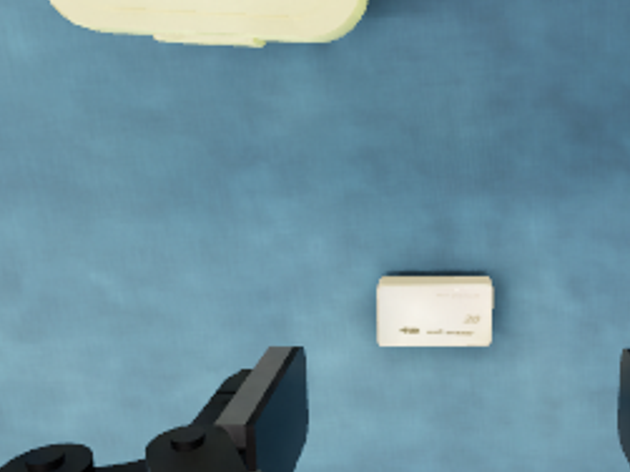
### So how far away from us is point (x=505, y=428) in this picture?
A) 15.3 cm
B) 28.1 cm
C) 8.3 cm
B)

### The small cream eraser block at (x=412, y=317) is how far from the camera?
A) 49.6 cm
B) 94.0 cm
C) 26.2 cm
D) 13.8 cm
C)

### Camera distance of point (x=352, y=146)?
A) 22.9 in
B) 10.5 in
B)

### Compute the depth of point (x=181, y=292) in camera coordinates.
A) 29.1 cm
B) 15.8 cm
A)

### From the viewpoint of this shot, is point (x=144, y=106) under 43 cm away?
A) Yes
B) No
A)

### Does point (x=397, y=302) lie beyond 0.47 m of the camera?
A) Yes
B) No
B)

